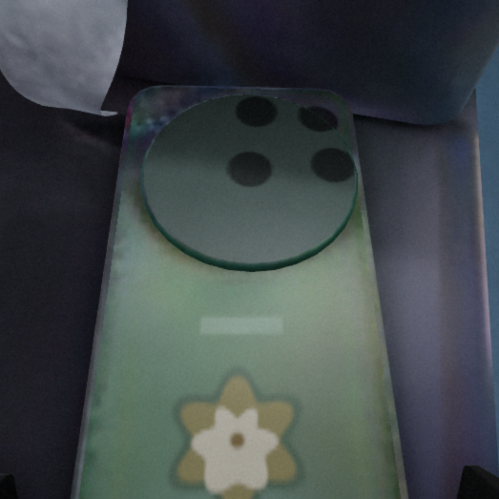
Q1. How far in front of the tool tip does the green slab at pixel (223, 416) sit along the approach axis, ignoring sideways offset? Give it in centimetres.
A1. 1.2 cm

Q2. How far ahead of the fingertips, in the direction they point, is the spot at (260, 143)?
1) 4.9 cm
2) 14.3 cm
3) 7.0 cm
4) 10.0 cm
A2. 3) 7.0 cm

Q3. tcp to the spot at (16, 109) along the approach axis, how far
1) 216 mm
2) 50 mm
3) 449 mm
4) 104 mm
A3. 4) 104 mm

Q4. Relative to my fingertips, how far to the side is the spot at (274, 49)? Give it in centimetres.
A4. 1.3 cm to the right

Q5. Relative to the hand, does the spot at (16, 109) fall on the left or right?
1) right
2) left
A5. 2) left

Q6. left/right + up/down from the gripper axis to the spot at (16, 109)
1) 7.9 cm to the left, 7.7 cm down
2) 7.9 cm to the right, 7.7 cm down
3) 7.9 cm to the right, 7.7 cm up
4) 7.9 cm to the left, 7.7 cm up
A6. 4) 7.9 cm to the left, 7.7 cm up

